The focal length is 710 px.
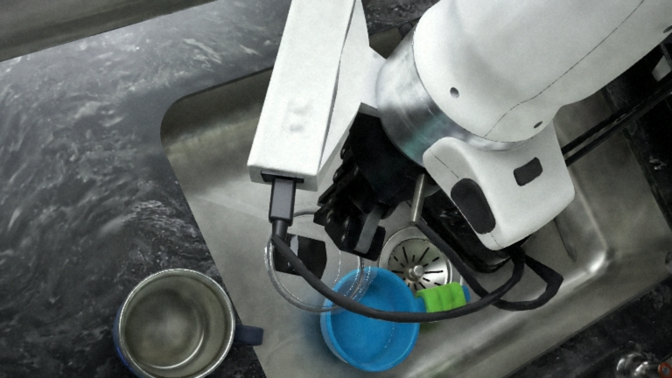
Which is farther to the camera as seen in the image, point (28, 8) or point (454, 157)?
point (28, 8)

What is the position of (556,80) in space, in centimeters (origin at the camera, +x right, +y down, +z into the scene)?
(9.6, -4.7, 31.2)

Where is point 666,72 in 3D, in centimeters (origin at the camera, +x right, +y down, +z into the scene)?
(39.2, -13.9, 84.7)

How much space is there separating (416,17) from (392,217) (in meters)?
0.252

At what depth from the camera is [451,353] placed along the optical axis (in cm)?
88.1

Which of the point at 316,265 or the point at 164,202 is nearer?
the point at 316,265

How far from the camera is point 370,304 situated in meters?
0.866

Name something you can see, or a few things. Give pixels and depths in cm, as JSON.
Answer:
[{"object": "blue steel mug", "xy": [177, 311], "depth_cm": 63.8}]

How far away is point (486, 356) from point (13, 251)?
544 mm

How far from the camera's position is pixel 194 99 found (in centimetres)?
73.7

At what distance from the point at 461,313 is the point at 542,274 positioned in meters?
0.084

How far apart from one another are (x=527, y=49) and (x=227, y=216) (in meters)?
0.577

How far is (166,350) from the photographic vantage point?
62.7 cm

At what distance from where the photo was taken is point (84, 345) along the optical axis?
0.618 metres

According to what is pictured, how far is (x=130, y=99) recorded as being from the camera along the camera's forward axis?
0.681 metres

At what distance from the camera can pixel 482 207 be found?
378 millimetres

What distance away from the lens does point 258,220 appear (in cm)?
84.6

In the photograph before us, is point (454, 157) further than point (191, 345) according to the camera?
No
